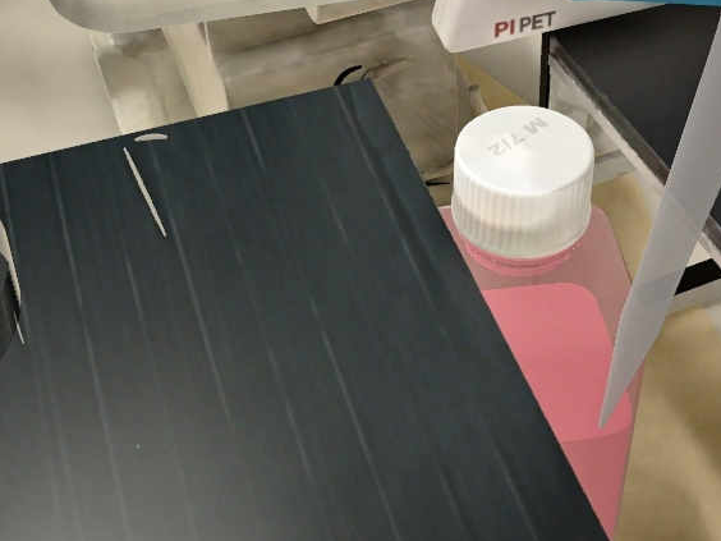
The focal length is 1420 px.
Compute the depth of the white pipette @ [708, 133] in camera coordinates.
0.343 m.
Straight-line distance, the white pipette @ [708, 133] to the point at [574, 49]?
0.143 m.
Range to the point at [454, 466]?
0.367 m.
